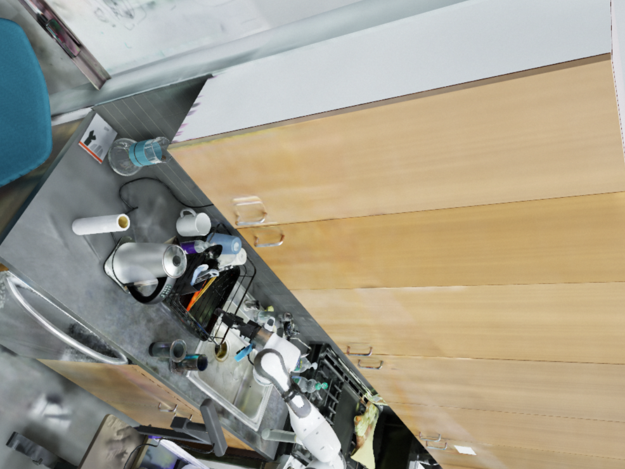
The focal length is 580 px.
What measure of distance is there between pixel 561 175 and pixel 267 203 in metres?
0.759

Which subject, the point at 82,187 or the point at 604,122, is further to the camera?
the point at 82,187

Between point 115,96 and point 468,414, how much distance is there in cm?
186.3

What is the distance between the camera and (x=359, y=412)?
3351 mm

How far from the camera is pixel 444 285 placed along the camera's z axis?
1713 mm

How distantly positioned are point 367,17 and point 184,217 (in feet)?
3.671

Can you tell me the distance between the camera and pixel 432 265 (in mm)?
1649

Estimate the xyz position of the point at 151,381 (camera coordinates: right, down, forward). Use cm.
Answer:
(-63.6, 58.1, 229.8)

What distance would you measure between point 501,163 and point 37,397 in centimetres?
233.8

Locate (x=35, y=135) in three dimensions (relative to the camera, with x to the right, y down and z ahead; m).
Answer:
(-0.911, -0.324, 1.904)

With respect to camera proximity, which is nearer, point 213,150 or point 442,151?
point 442,151

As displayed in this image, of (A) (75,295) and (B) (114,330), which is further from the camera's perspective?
(B) (114,330)

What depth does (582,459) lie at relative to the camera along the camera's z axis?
98.52 inches

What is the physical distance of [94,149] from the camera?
1956 mm

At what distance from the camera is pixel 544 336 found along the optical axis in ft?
5.868

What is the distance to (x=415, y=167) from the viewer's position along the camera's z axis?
53.06 inches

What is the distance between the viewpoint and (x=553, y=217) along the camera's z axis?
4.457ft
